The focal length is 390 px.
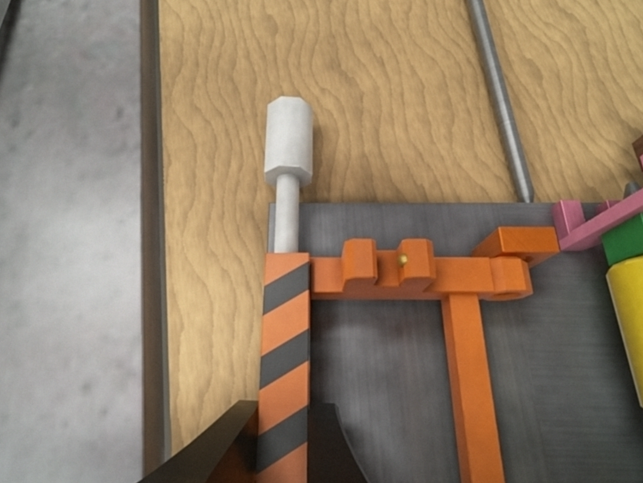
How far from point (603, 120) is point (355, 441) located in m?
0.157

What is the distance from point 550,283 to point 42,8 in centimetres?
22.8

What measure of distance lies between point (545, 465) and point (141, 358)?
4.74 inches

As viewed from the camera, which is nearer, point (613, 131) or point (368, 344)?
point (368, 344)

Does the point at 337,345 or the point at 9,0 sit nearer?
the point at 337,345

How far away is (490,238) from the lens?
0.118 m

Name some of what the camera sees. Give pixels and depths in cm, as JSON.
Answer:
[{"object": "rod", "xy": [518, 178], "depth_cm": 14.6}, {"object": "pink bracket", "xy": [616, 212], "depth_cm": 10.9}]

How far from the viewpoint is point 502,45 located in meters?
0.175

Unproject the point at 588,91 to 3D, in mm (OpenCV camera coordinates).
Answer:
(112, -63, 167)

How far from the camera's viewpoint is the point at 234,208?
14.5 centimetres

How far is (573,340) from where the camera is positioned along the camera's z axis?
12.3 cm

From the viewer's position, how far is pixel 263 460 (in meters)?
0.090

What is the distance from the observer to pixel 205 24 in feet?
0.578

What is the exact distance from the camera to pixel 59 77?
0.507ft

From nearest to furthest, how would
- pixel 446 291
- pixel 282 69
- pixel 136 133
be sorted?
1. pixel 446 291
2. pixel 136 133
3. pixel 282 69

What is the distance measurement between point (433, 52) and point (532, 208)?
0.082m

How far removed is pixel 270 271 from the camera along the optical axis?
105 millimetres

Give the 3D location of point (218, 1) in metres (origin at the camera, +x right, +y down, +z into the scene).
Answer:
(-0.048, -0.110, 0.181)
